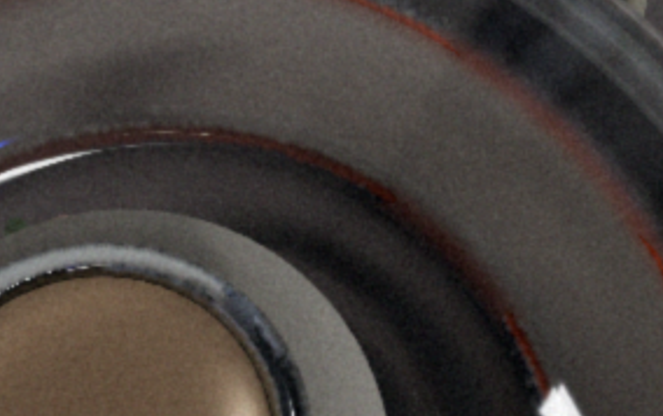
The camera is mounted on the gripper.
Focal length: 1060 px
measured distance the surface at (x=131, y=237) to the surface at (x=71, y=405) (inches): 1.5
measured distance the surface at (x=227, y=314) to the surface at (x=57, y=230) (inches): 1.5
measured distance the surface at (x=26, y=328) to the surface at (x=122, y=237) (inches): 1.3
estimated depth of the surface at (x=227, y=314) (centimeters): 11.3
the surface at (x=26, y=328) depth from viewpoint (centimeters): 11.0
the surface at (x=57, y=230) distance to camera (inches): 5.6
